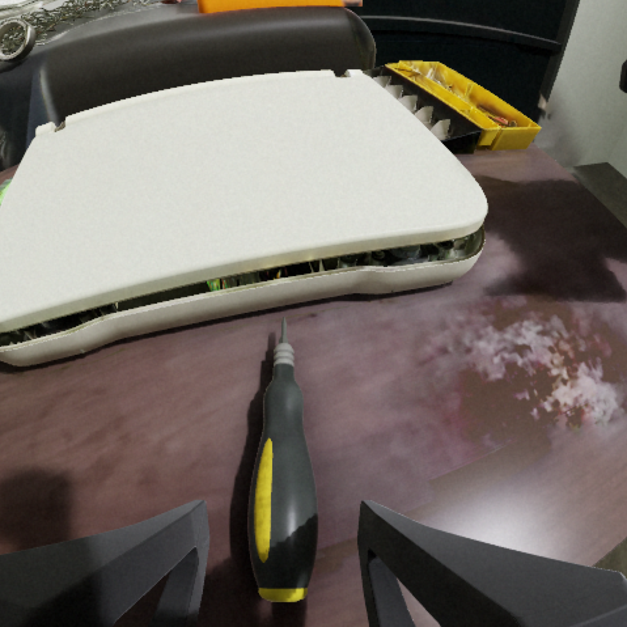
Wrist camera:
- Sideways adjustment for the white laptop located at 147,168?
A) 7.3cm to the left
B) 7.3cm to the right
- A
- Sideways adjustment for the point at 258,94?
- 2.0cm to the left
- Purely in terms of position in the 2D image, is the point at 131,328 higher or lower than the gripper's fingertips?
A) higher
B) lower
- A
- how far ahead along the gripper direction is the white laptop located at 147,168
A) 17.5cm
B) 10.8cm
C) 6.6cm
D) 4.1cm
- B
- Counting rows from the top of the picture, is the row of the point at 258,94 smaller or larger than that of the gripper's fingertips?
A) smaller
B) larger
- A
